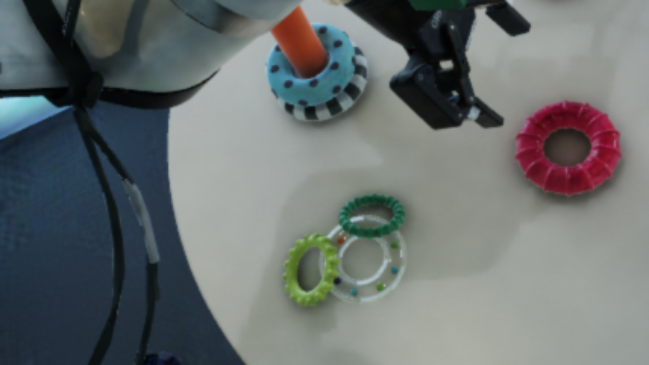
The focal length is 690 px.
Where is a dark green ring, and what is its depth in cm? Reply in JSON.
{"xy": [363, 232], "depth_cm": 63.0}
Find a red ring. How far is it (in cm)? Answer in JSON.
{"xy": [587, 124], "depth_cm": 63.9}
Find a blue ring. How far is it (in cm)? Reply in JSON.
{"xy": [297, 97], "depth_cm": 70.3}
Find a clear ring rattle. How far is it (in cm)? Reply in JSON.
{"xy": [398, 249], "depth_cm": 63.1}
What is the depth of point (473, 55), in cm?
73.4
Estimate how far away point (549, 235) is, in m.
0.624
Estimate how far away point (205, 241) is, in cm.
70.9
